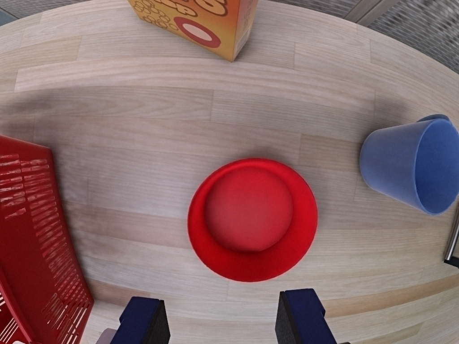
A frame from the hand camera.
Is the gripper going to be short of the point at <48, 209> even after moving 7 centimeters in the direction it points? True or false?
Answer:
true
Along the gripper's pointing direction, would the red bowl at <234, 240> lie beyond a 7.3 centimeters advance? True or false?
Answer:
true
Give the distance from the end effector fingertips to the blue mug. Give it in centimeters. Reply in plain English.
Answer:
The gap between the jaw tips and the blue mug is about 19 centimeters.
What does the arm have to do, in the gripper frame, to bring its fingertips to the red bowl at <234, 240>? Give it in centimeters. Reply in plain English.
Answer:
In the end effector's own frame, reaching the red bowl at <234, 240> takes a move of 1 centimeter to the right, 5 centimeters down and 18 centimeters forward.
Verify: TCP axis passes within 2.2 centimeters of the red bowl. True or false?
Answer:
false
